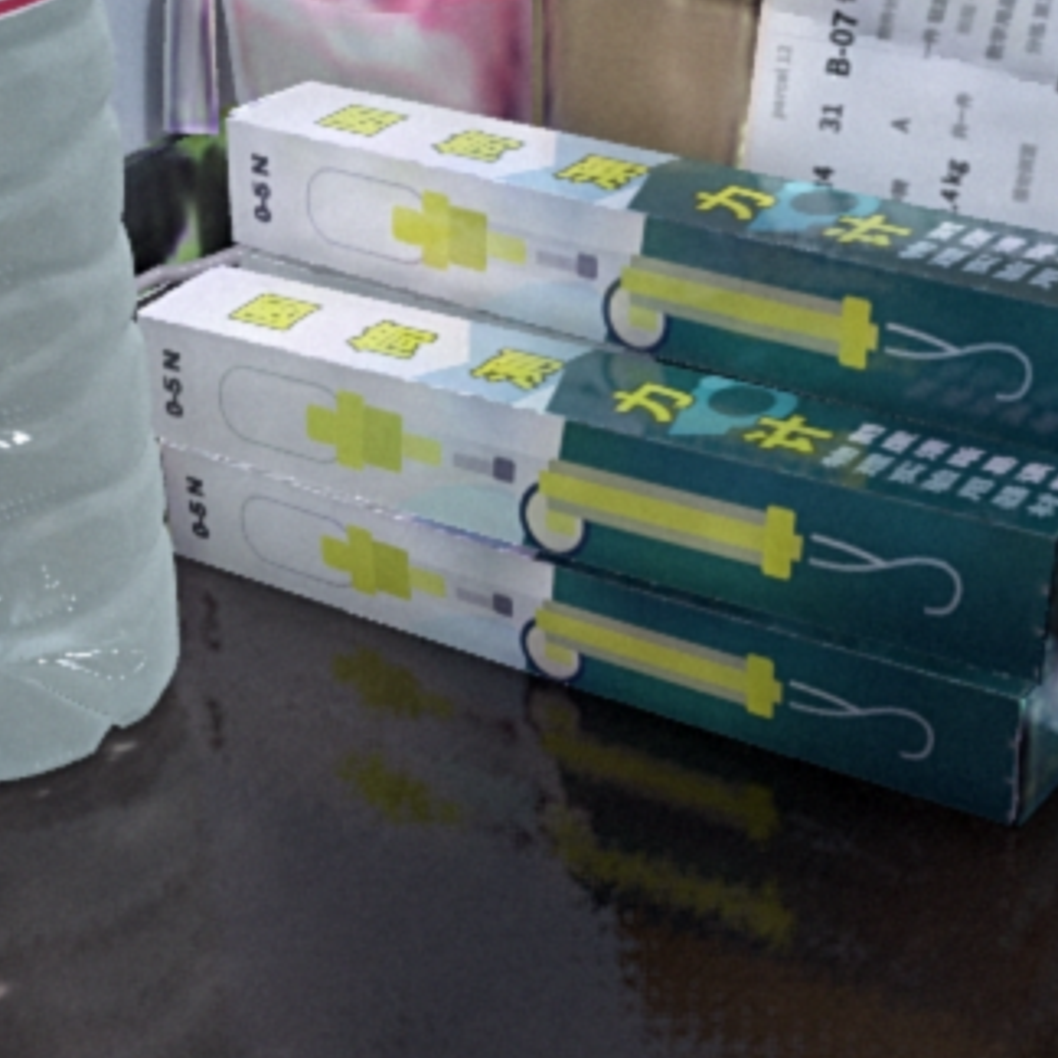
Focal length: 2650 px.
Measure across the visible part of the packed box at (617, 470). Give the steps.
Real span ≈ 4.7 cm
Edges: (595, 567), (643, 359)
Span in pixels = √((643 - 595)² + (567 - 359)²) = 213 px
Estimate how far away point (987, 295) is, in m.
0.51
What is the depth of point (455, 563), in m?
0.58
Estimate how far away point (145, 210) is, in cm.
75.8
